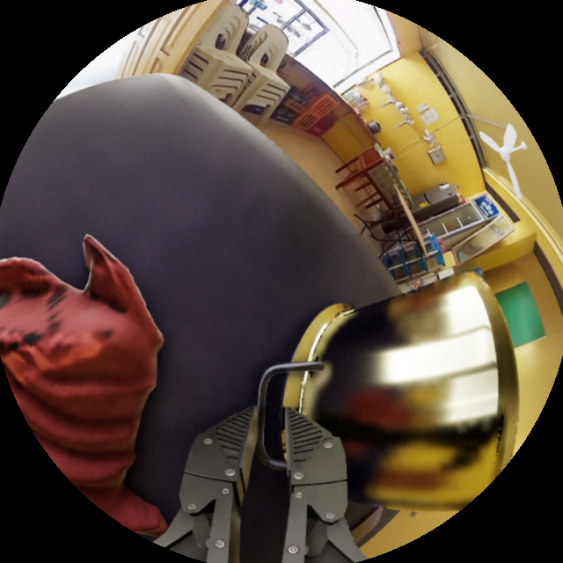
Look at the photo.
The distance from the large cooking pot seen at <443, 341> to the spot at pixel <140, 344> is 0.170 metres.
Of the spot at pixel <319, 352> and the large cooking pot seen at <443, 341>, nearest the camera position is the large cooking pot seen at <443, 341>.
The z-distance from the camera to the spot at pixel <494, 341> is 0.060 metres.
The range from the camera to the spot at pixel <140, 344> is 0.082 metres.
